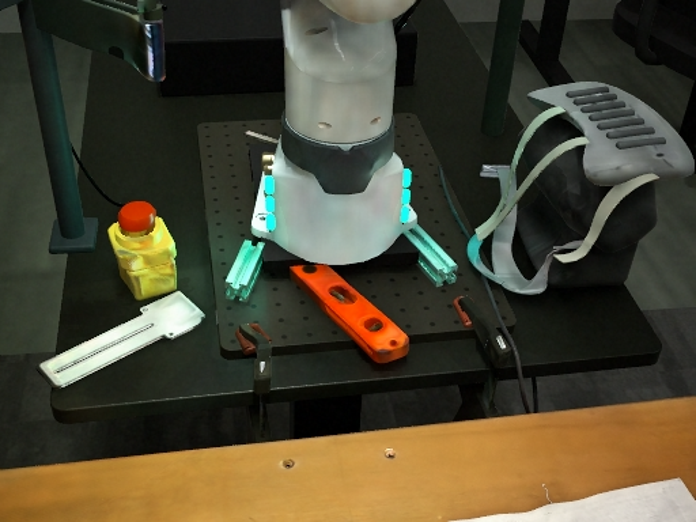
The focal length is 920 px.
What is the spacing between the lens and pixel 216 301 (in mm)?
964

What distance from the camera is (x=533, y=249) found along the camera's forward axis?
1048 millimetres

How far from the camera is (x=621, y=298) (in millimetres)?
1014

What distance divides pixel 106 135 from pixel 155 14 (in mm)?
496

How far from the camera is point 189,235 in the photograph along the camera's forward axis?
1.074 metres

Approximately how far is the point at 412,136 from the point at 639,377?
1030 mm

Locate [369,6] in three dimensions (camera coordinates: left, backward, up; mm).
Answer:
(-17, -747, 208)

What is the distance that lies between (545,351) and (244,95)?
0.640 meters

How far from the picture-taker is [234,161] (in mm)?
1185

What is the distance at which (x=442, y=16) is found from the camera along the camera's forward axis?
161.3cm

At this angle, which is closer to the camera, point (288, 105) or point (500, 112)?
point (288, 105)

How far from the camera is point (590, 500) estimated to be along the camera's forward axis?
0.685 meters

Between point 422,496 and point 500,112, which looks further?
point 500,112

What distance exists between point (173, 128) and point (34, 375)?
0.903 metres

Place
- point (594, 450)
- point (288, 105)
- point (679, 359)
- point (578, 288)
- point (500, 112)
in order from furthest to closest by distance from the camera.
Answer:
1. point (679, 359)
2. point (500, 112)
3. point (578, 288)
4. point (288, 105)
5. point (594, 450)

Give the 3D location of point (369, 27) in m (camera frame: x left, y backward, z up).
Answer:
(-0.020, -0.880, 0.224)

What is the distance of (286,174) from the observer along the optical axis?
955 millimetres
